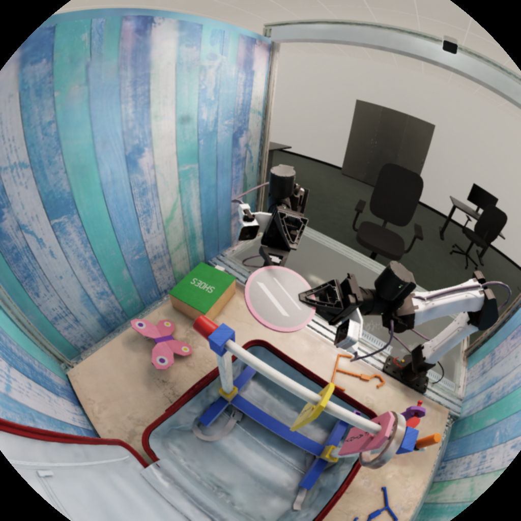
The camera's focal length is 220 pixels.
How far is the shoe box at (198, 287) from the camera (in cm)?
79.7
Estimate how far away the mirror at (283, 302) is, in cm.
37.5
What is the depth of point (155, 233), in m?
0.663
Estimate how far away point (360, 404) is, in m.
0.421
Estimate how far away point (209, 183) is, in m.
0.744
